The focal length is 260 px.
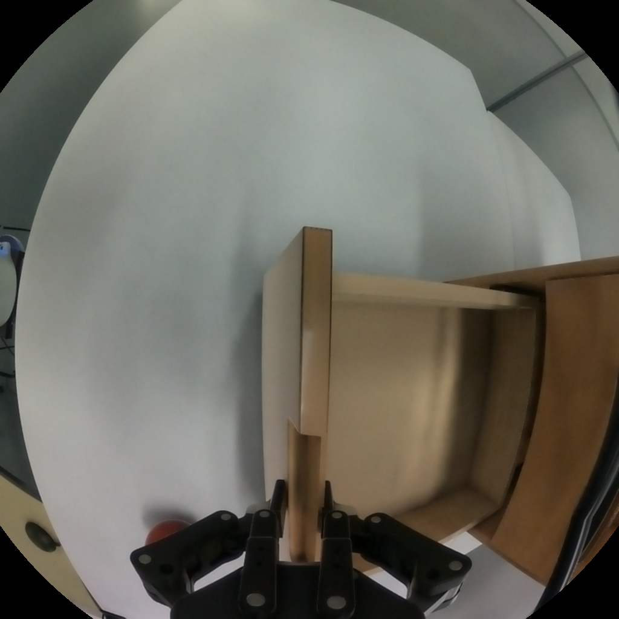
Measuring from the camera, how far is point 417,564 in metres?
0.06

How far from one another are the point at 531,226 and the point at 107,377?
826 millimetres

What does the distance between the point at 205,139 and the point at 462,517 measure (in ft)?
1.86

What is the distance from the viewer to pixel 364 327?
230 millimetres

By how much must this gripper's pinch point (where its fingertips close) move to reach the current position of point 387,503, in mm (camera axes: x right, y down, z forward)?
(96, 110, 96)

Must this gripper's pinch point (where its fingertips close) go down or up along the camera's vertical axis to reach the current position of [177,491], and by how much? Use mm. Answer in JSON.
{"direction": "down", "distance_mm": 104}

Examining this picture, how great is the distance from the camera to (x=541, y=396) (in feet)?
0.55

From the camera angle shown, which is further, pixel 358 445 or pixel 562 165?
pixel 562 165

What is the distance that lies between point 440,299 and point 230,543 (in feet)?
0.66

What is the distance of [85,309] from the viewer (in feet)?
0.71

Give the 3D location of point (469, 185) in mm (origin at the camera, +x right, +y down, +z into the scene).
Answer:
(290, -224, 371)

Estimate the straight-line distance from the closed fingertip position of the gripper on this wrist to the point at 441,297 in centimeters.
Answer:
16.6

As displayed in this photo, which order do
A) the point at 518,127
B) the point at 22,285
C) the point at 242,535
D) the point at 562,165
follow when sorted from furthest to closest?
the point at 518,127 > the point at 562,165 > the point at 22,285 > the point at 242,535

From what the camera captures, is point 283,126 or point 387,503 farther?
point 283,126

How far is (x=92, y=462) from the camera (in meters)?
0.20

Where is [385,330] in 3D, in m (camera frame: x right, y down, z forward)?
(0.072, 0.020, 0.237)

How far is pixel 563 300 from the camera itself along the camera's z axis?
0.15 m

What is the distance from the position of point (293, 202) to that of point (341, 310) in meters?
0.14

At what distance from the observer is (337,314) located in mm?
224

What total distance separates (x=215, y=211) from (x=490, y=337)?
1.213ft

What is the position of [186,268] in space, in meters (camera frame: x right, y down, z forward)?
(-0.129, -0.043, 0.250)

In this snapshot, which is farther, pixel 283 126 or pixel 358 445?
pixel 283 126

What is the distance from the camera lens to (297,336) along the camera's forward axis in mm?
115

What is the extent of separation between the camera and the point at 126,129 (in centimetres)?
22.4

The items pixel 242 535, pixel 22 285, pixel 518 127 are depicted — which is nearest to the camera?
pixel 242 535

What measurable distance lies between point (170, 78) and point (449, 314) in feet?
1.65

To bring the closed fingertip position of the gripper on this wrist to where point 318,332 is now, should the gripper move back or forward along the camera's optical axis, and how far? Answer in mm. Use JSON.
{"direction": "back", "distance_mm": 30}
